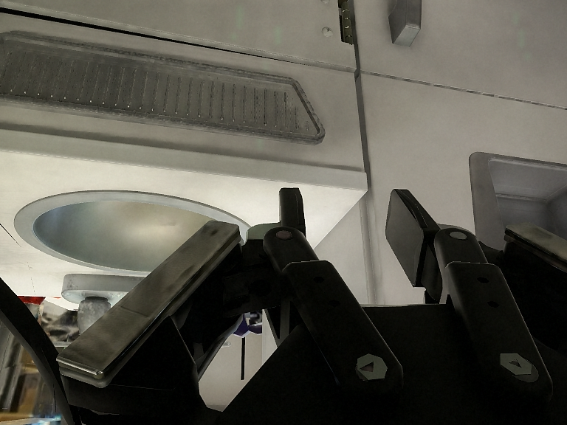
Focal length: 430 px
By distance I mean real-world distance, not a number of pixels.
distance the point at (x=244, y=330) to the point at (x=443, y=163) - 123.7cm
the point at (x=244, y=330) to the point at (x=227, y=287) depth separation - 129.5cm
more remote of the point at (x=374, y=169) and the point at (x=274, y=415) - the point at (x=374, y=169)
